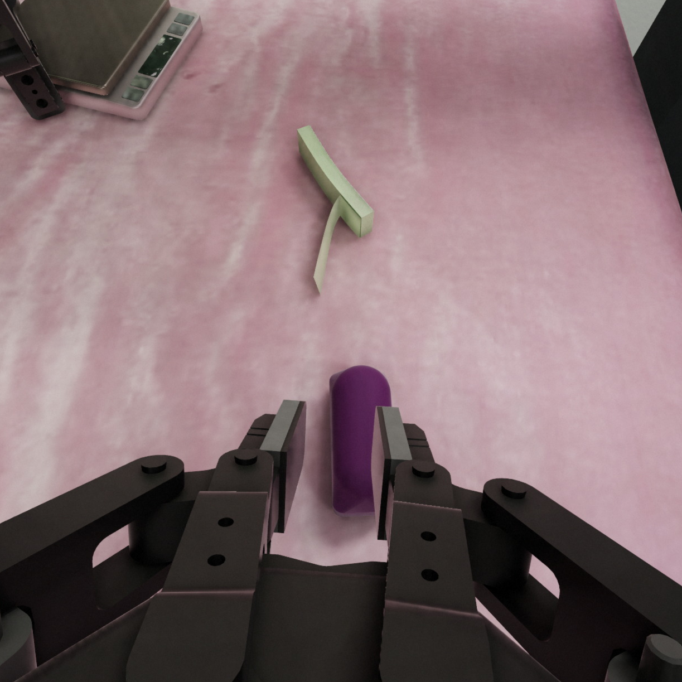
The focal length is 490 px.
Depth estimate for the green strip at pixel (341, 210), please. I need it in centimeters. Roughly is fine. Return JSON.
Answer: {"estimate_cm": 29}
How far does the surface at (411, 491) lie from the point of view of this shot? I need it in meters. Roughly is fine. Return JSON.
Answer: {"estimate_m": 0.10}
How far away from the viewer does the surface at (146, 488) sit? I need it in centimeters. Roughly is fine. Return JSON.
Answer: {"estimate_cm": 10}
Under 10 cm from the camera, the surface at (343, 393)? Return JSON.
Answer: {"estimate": false}
